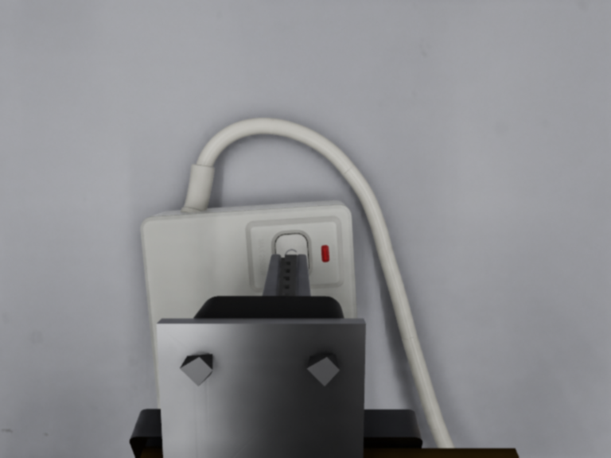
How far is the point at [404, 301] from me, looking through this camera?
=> 189mm
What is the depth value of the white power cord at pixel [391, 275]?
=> 190mm
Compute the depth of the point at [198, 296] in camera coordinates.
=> 175mm
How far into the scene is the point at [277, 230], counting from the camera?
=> 171mm
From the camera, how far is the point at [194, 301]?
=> 175mm
